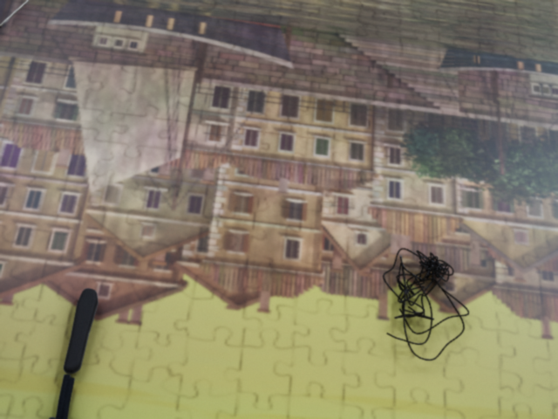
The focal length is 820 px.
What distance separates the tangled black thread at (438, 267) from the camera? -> 29.6 centimeters
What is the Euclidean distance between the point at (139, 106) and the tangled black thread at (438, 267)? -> 13.1 centimeters
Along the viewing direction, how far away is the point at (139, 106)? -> 32.4 centimeters
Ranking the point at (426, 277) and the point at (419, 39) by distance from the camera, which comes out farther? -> The point at (419, 39)
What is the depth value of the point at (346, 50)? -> 35.0 centimeters
